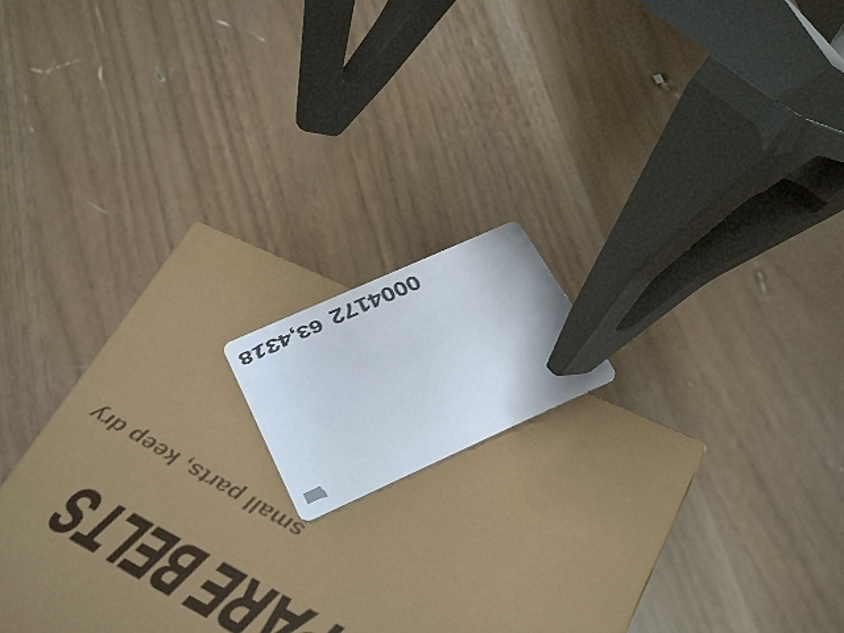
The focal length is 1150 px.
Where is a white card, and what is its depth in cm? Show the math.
Pixel: (423, 361)
Opposite edges: (262, 435), (566, 296)
Apparent size = sqrt((566 - 262)^2 + (435 - 296)^2) = 334 px
Real size: about 8.7 cm
Distance = focal length * real size / apparent size = 1150 * 8.7 / 334 = 30.0 cm
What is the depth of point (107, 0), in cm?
47.9
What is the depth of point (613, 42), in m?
0.46
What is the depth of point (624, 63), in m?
0.45
